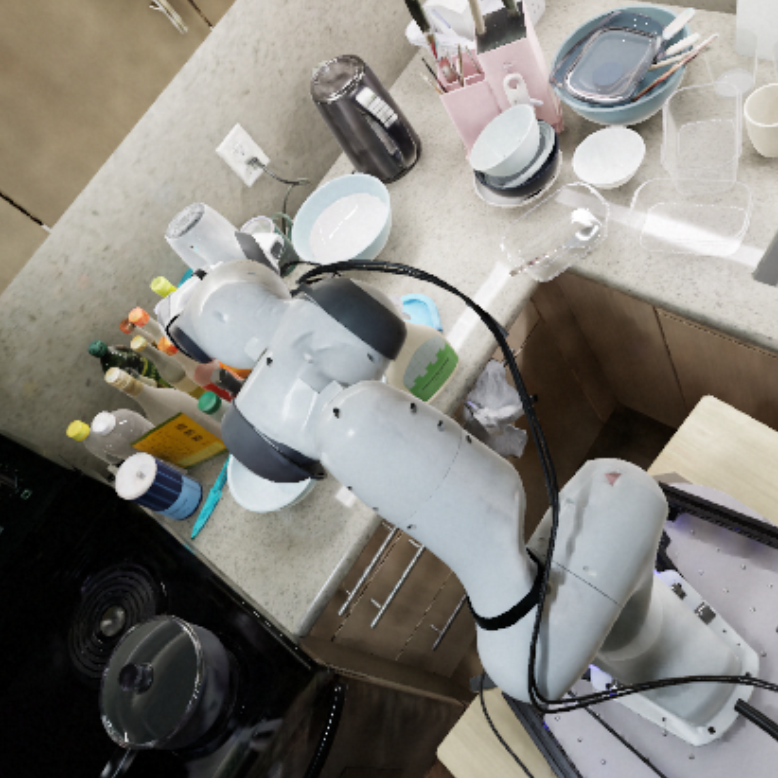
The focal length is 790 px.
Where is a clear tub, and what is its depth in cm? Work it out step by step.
Pixel: (654, 228)
Opposite edges: (628, 210), (749, 220)
Apparent span = sqrt((749 - 628)**2 + (220 - 210)**2) = 121 px
True span ~ 19.9 cm
Distance = focal length * true span / apparent span = 790 * 19.9 / 121 = 129.9 cm
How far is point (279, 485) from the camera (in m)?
1.443
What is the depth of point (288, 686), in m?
1.204
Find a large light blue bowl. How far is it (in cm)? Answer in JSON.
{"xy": [330, 190], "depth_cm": 163.3}
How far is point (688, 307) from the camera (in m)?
1.296
